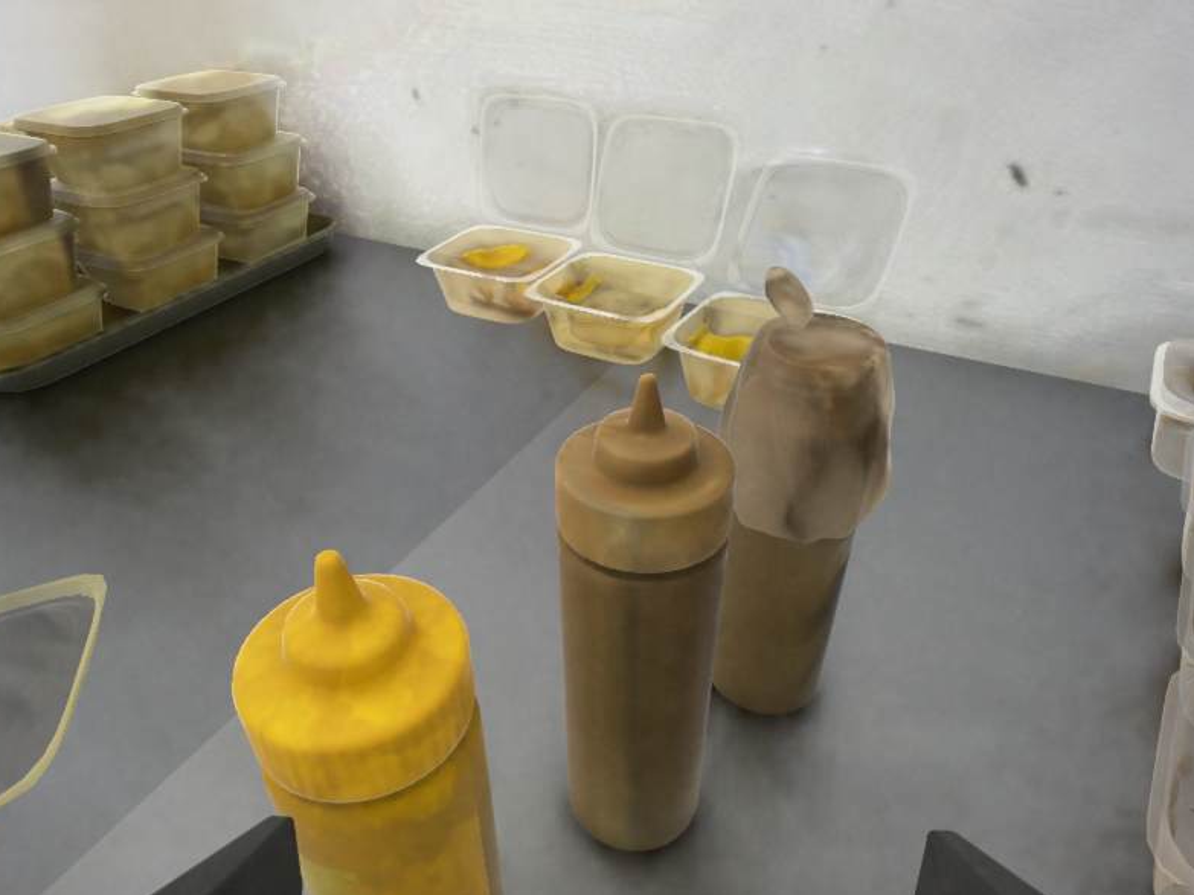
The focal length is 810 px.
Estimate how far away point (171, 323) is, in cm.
76.3
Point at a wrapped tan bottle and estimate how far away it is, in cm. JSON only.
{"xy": [836, 441], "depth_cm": 29.5}
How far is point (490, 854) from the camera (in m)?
0.237
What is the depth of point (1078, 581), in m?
0.464
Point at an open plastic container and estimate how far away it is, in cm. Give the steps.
Pixel: (664, 209)
Edge pixels: (651, 260), (677, 119)
Size in pixels = sqrt((677 - 651)**2 + (260 - 119)**2) = 143 px
Physical size ~ 11.9 cm
Depth = focal length * physical size / size in pixels = 810 * 11.9 / 143 = 67.4 cm
